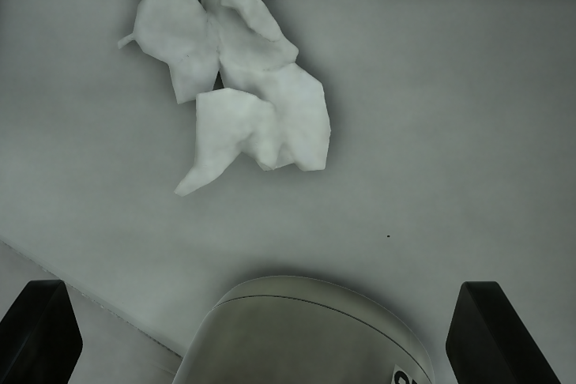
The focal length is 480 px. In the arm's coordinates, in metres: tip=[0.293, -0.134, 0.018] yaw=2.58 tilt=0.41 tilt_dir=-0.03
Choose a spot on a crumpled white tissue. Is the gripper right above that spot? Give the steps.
Crumpled white tissue: at (260, 124)
Where the gripper would land: (363, 77)
Gap right in the image: about -0.034 m
Gap up in the image: about -0.013 m
Image right, in the arm's axes = (cos(yaw), sin(yaw)) = (cos(2.58), sin(2.58)) = (-0.846, 0.533)
Image up, in the arm's axes = (-sin(yaw), cos(yaw)) = (-0.533, -0.846)
Move = gap right * image right + gap up * image up = -0.034 * (-0.846, 0.533) + (-0.013) * (-0.533, -0.846) = (0.036, -0.007) m
Target = tip + move = (0.293, -0.134) + (0.036, -0.007) = (0.329, -0.141) m
Length of the move = sqrt(0.036^2 + (-0.007)^2) = 0.037 m
Lined up (within 0.02 m)? 0.037 >= 0.02, so no
